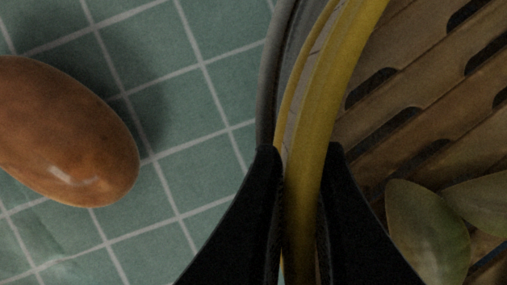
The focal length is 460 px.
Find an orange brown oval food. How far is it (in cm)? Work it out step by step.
Location: (46, 151)
Opposite edges: (21, 183), (85, 86)
Span in the image = sqrt((85 - 21)**2 + (183 - 86)**2) = 116 px
Actual span ~ 5.5 cm
Depth = focal length * actual span / span in the image = 460 * 5.5 / 116 = 21.8 cm
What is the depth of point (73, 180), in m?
0.21
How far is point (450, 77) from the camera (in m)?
0.14
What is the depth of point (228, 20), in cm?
25.2
